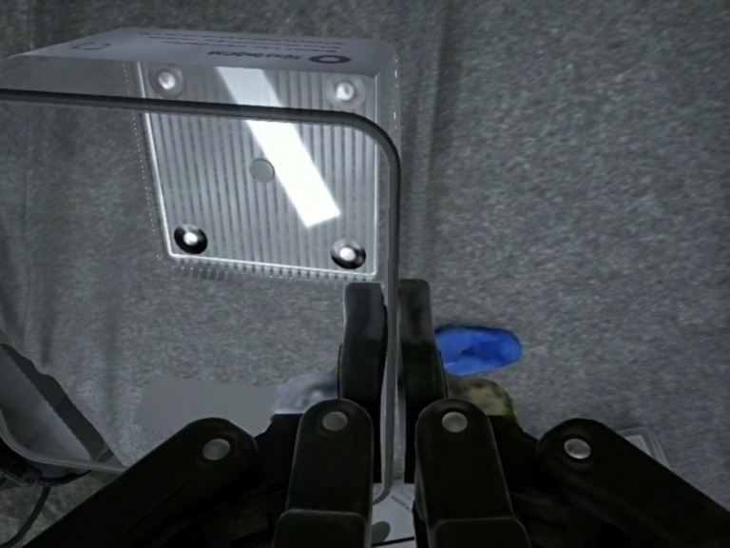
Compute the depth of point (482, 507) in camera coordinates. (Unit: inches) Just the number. 4.3
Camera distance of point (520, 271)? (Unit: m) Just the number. 0.385
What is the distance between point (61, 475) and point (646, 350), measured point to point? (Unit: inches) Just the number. 16.7
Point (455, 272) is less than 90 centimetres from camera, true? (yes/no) yes
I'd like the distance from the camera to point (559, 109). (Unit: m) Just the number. 0.336
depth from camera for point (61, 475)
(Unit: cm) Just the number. 56.8
